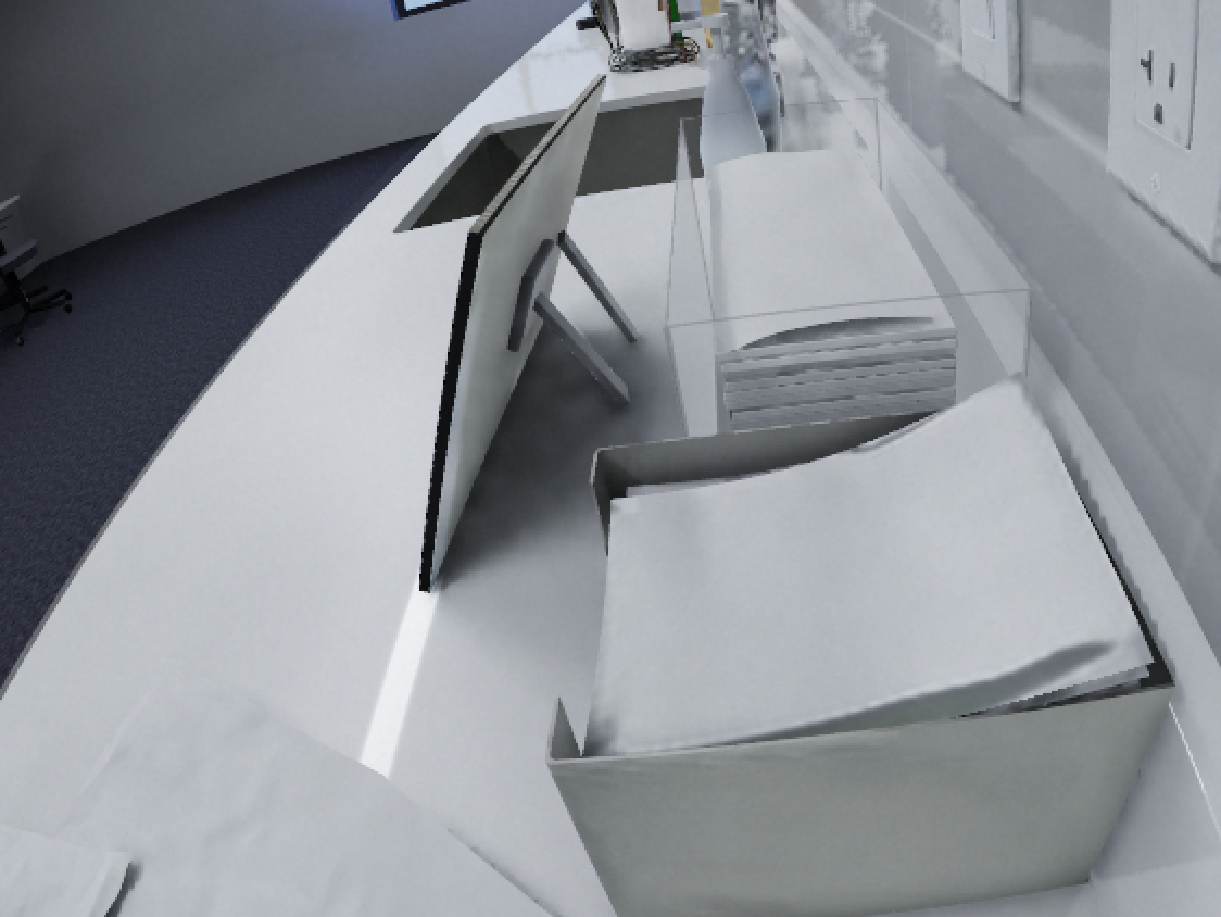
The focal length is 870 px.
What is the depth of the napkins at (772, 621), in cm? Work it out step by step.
Actual size ≈ 15.6 cm
Endpoints: (595, 678), (1090, 521)
Apparent size = sqrt((1090 - 595)^2 + (678 - 521)^2) = 519 px
Distance from the camera = focal length * actual size / apparent size = 870 * 15.6 / 519 = 26.2 cm
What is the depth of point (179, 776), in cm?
36.4
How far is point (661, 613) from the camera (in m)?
0.276
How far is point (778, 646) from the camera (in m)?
0.255
